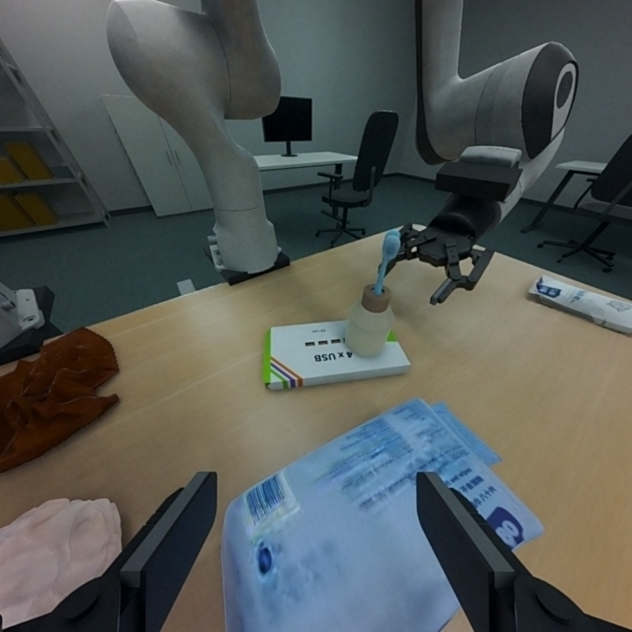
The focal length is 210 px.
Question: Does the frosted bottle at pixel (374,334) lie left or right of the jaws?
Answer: right

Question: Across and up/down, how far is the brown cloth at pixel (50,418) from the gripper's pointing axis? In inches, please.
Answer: 12.6 to the left and 1.8 down

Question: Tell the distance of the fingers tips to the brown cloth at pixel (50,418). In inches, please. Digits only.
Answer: 14.2

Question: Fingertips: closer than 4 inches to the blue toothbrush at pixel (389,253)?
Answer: No.

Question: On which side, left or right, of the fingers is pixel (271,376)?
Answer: left

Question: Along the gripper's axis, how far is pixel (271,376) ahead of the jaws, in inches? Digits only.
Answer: 8.2

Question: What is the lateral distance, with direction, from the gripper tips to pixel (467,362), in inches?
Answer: 10.2 to the right

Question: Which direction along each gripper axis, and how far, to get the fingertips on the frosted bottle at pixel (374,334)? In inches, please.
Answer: 3.2 to the right, 2.1 up and 7.6 forward

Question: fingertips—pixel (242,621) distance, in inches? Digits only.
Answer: 4.2

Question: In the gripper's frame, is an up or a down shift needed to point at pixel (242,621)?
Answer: down

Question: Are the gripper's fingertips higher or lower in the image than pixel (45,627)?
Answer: Higher.

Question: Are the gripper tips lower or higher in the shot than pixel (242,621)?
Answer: Higher.

